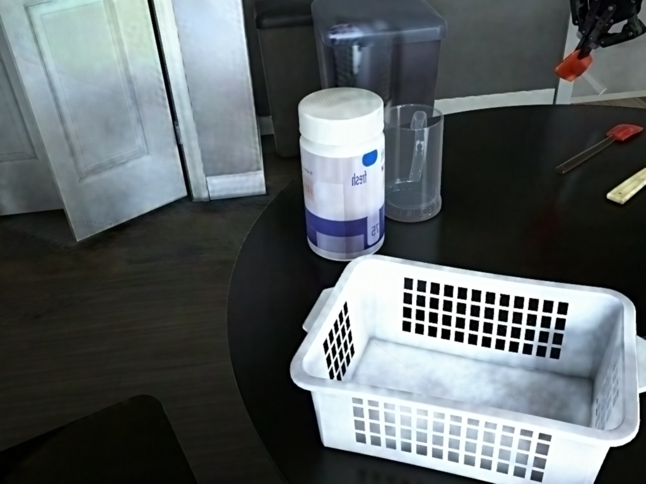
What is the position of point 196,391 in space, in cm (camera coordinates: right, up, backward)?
(-33.6, -39.8, -168.5)

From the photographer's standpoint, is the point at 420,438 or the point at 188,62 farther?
the point at 188,62

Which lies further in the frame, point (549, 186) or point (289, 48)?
point (289, 48)

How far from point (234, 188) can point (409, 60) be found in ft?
2.79

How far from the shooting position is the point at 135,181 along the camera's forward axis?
2.30 metres

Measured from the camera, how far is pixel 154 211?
8.031 ft

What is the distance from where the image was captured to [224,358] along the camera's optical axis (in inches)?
70.05

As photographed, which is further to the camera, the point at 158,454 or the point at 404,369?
the point at 158,454

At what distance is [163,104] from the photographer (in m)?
2.24

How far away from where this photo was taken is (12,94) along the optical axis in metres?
2.18

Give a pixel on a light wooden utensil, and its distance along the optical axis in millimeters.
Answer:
(628,189), 956 millimeters

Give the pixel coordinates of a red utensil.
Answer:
(569, 70)

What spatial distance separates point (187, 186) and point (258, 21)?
2.330 feet

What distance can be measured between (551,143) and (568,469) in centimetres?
71.7

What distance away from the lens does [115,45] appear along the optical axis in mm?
2051

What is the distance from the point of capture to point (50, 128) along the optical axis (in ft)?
6.63

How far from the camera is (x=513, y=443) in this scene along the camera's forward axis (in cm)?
53.1

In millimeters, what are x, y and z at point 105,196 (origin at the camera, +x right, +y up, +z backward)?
(-771, 162, -2248)

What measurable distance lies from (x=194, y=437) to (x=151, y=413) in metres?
0.56

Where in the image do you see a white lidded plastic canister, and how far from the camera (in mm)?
(337, 224), 828 mm

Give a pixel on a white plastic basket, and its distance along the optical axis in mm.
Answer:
(506, 438), 614 mm

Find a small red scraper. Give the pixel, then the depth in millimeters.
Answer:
(620,129), 1121 millimeters
